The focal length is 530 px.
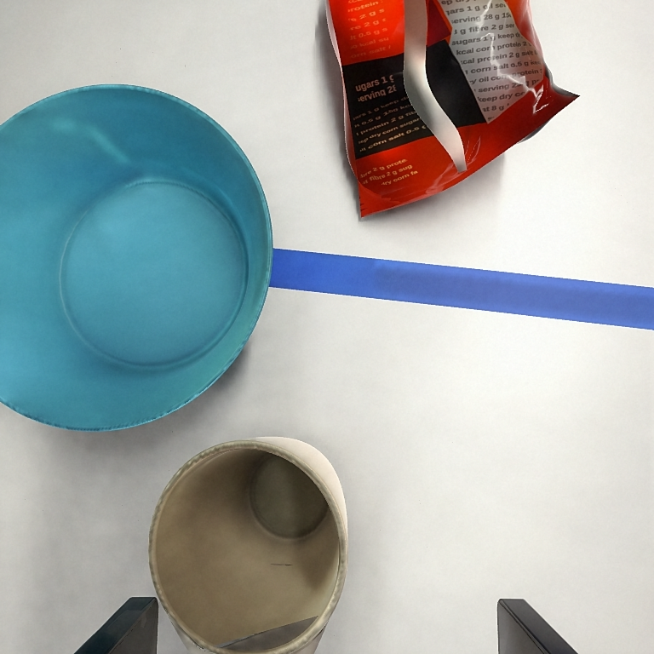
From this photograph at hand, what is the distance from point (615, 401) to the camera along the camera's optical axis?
0.959 ft

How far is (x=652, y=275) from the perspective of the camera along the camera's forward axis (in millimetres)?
296

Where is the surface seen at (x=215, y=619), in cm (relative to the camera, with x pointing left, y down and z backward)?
(4.6, 12.2, -22.1)

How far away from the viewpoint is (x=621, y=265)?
29.9 centimetres

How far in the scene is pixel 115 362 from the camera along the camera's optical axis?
32.2 cm

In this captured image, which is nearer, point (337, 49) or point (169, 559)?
point (169, 559)

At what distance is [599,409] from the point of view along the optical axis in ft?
0.961

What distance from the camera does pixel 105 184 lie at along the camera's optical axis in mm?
326

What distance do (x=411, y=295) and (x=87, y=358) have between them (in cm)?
19.6

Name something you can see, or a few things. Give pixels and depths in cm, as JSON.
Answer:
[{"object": "beige cup", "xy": [249, 519], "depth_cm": 30.1}, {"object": "red snack bag", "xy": [454, 106], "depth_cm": 26.0}]

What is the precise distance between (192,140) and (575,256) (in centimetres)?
22.2

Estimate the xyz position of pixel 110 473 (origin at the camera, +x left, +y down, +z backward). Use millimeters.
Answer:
(130, 88, -319)

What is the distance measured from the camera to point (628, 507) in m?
0.287

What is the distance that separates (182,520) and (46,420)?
0.279ft

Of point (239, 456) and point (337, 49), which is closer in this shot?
point (239, 456)

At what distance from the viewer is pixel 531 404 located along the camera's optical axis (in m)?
0.297

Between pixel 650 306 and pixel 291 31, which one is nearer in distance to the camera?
pixel 650 306

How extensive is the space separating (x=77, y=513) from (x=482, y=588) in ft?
0.784
